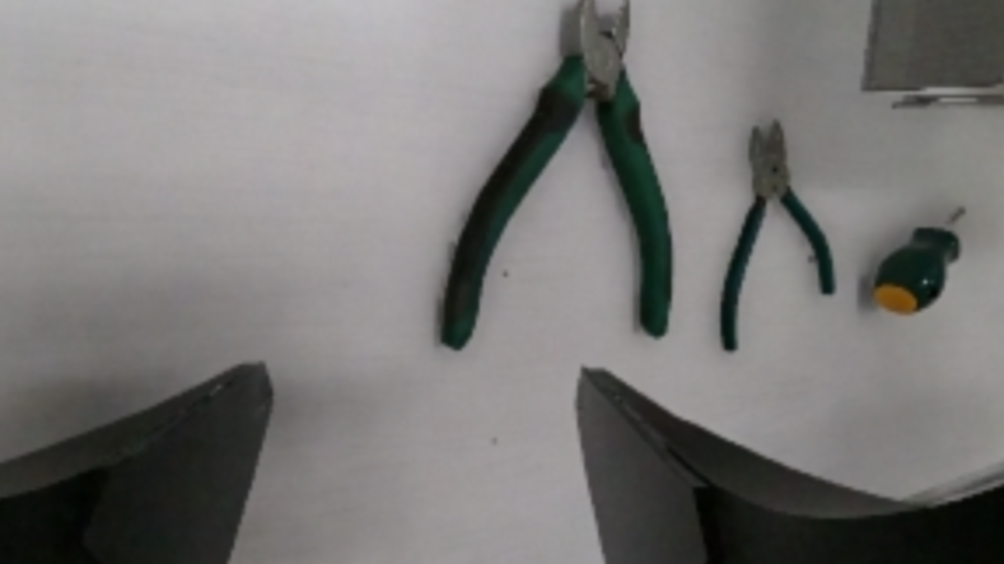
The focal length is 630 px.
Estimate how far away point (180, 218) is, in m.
0.213
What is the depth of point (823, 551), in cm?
5.4
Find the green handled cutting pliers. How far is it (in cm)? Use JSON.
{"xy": [596, 71], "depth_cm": 26.3}
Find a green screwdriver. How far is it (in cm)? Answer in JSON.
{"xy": [932, 253], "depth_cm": 38.4}
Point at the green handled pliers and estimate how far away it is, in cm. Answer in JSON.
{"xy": [760, 159], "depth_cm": 32.7}
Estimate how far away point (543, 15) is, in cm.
26.2
